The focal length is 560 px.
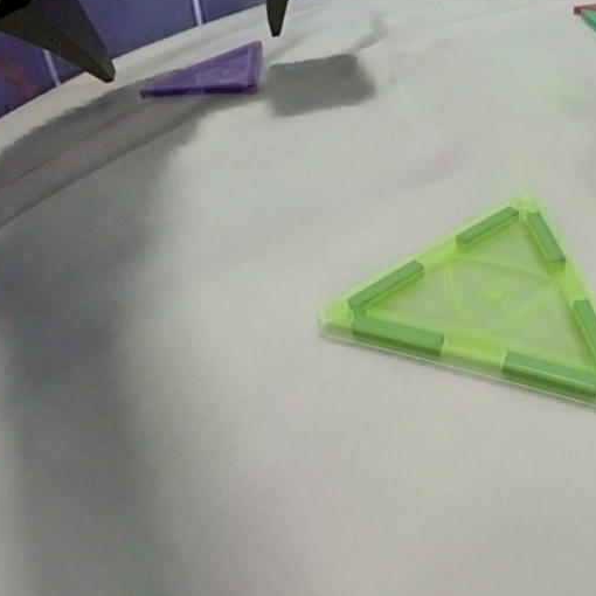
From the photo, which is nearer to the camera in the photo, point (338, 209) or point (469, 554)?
point (469, 554)

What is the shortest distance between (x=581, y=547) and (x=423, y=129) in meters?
0.152

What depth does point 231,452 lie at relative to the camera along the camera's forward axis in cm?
11.0

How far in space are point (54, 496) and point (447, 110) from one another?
0.182 metres

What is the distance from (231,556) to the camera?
0.305 feet

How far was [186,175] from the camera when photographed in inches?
7.80

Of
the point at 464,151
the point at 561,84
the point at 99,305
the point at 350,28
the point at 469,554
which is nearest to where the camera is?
the point at 469,554

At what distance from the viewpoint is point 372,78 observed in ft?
0.762

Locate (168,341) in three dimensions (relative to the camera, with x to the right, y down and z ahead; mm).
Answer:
(-32, 10, 137)

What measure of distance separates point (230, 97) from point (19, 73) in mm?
191

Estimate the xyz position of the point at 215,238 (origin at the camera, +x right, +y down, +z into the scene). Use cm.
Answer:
(-2.4, -1.8, 16.4)

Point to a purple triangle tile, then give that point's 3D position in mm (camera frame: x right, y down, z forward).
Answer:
(234, 73), at (-32, -110, 255)

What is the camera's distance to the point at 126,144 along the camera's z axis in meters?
0.234

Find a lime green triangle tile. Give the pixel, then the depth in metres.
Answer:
(487, 305), 0.117 metres

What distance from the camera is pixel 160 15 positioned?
0.361 meters

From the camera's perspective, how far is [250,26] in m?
0.338

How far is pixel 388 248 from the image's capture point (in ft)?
0.477

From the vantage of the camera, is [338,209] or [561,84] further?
[561,84]
